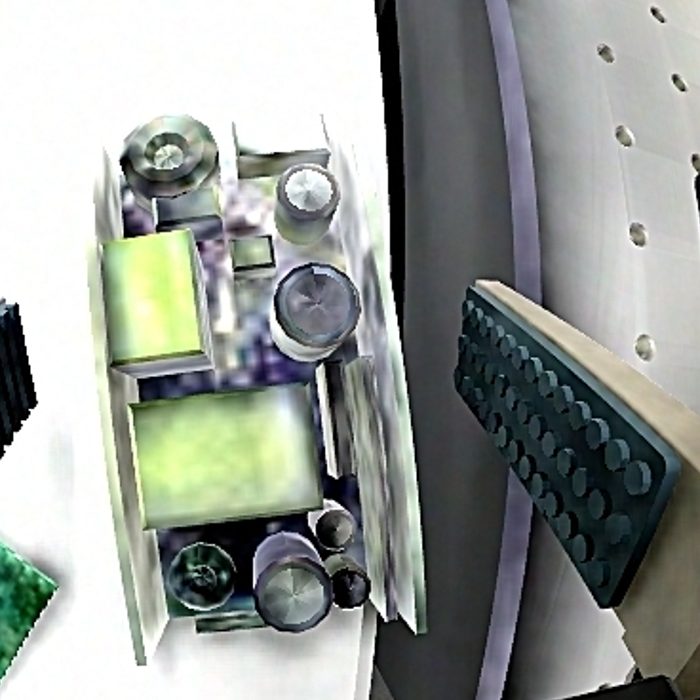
Please report the distance between the lens and point column 278, row 61. Reply in plain English.
Approximately 131 millimeters.
In this picture, how far from the camera is the electronic module located at column 240, row 295? Reply in plain English.
Its depth is about 115 millimeters.
Report the depth value at point column 181, row 668. Reply in plain English.
Point column 181, row 668 sits about 107 millimeters away.
Quick check: how far is point column 388, row 379 from the electronic module located at column 240, row 295? Reply in plain English.
~38 millimeters
In the actual world, point column 130, row 377 is how far from point column 181, row 668? Reply in plain English.
~66 millimeters
Can you tell how far point column 187, row 250 is from the camera? Reply in plain English.
I'd estimate 91 millimeters.
